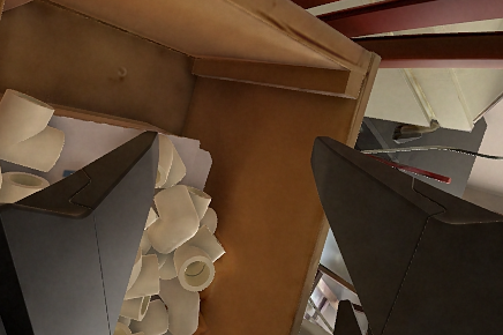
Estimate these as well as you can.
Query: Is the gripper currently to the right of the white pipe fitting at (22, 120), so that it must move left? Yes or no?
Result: yes
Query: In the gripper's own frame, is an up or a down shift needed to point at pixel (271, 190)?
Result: down
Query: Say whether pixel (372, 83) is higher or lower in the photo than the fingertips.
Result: higher
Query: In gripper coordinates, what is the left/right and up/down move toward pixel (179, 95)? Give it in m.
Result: left: 0.050, down: 0.115
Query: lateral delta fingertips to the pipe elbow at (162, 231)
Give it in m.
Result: left: 0.052
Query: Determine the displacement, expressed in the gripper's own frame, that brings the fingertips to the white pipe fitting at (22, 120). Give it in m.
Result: left: 0.135, down: 0.041, forward: 0.112
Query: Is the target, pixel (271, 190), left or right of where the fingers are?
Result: right
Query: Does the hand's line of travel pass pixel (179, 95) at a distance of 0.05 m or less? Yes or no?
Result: no
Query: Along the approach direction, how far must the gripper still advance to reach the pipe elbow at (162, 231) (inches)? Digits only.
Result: 5.4
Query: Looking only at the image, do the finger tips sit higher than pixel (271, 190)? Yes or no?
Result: yes
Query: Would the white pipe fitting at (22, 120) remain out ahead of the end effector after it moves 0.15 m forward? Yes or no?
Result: no
